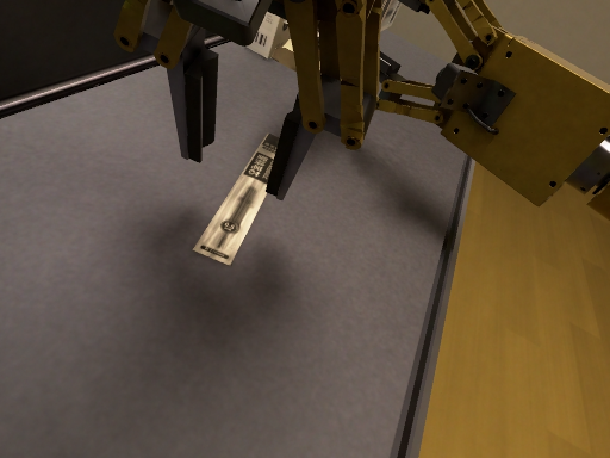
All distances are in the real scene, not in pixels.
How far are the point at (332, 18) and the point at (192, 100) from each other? 9.0 cm
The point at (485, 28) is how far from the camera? 29.2 cm
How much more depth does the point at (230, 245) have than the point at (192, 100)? 8.1 cm
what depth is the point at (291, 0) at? 13.3 cm
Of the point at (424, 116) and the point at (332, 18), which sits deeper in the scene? the point at (424, 116)
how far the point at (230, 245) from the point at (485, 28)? 23.7 cm
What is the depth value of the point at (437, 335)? 30.6 cm
